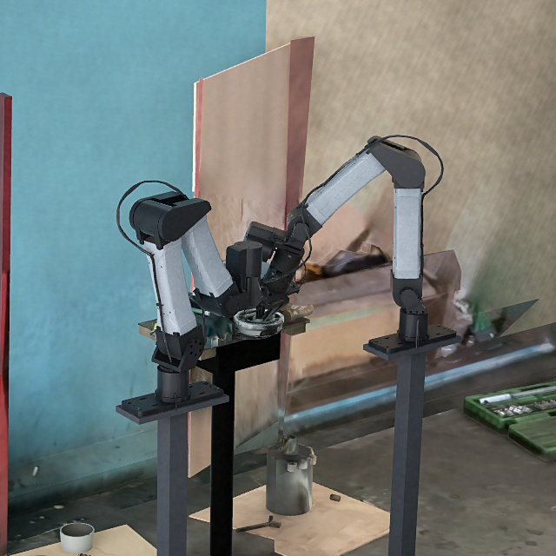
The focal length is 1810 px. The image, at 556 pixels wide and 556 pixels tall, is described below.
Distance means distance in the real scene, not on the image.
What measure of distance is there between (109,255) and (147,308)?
0.193 meters

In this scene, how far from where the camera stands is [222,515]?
4078 mm

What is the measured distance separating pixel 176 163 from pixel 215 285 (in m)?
1.088

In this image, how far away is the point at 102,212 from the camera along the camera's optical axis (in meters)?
4.385

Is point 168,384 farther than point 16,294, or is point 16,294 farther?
point 16,294

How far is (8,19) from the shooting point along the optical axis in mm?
4088

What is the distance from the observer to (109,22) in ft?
13.975

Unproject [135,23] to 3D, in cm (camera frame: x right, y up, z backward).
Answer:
(-34.1, 60.6, -430.7)

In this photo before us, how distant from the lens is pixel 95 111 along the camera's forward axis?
429.9 cm

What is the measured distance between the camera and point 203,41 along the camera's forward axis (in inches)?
175.07

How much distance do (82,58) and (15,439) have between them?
3.074 ft

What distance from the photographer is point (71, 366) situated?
4444mm

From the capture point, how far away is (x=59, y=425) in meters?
4.466

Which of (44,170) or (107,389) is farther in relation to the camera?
(107,389)

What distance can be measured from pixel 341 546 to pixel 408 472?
362mm

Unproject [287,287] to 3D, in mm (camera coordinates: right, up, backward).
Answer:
(19, -21, -3813)

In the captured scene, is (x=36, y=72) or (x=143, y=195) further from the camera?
(x=143, y=195)
